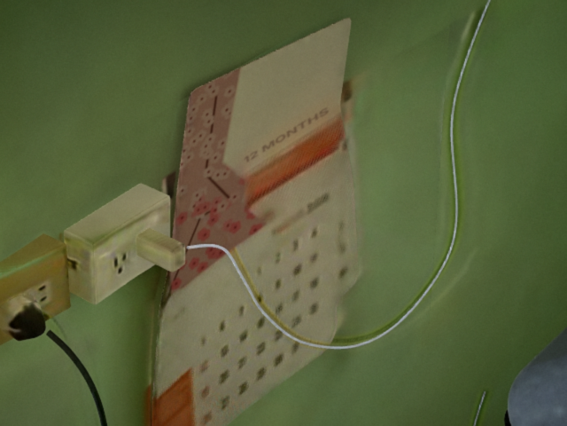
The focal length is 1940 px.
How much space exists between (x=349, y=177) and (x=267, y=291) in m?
0.18

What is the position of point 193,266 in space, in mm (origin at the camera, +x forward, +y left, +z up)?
(2055, 95, -57)

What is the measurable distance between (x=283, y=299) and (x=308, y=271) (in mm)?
54

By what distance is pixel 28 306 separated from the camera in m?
1.82

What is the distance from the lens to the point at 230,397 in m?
2.20

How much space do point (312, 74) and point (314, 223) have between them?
0.638 ft

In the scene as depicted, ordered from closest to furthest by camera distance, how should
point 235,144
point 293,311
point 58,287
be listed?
1. point 58,287
2. point 235,144
3. point 293,311

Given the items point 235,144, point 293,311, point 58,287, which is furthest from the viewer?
point 293,311

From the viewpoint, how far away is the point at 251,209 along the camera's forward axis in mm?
2134

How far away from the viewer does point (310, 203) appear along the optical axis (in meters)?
2.24

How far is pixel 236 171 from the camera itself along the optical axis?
6.844 feet

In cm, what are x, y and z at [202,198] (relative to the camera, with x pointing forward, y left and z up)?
(204.1, 8.5, 1.5)

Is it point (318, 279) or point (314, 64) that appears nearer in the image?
point (314, 64)

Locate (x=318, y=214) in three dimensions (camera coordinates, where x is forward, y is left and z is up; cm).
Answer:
(225.7, -4.1, -0.2)

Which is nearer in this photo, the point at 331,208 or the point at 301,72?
the point at 301,72

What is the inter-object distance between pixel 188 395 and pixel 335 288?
29.9 centimetres

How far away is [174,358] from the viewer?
2.07 m

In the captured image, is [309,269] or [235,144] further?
[309,269]

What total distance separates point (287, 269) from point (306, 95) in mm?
211

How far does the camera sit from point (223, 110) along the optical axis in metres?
2.03

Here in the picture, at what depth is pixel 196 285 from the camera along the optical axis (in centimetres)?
206.9

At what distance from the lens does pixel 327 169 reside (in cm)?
224.5

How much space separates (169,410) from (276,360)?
0.22 metres
